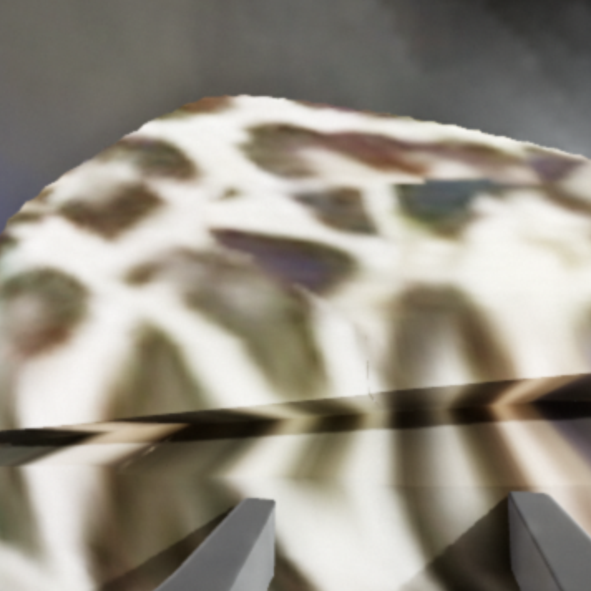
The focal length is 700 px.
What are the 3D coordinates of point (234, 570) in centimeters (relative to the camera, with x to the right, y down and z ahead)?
(-0.6, 3.0, 8.2)

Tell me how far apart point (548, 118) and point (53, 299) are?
121 mm

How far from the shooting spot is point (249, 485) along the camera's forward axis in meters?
0.101

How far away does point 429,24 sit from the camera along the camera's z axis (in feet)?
0.575

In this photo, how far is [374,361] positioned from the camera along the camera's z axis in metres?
0.099

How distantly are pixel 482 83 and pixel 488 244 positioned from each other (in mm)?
84

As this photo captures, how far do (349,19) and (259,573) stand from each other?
0.456ft

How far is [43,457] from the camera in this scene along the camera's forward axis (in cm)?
11.8

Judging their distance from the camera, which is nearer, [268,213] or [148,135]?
[268,213]

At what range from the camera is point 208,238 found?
0.121 m

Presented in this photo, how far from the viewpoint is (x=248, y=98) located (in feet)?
0.466

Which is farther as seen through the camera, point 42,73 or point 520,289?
point 42,73

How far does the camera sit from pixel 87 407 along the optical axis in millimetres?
110

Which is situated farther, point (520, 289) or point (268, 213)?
point (268, 213)

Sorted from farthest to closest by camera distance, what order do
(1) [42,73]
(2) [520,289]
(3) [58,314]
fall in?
(1) [42,73] > (3) [58,314] > (2) [520,289]

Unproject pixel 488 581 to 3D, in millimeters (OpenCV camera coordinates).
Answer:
(25, 37, 92)

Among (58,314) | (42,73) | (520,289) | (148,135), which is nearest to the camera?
(520,289)

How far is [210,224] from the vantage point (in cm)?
12.3

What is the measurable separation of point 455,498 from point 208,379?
0.039 meters

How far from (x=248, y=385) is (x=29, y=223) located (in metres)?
0.059

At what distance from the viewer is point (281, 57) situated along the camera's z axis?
0.180 metres

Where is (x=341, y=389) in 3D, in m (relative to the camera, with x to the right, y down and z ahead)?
(0.007, 0.013, 0.099)
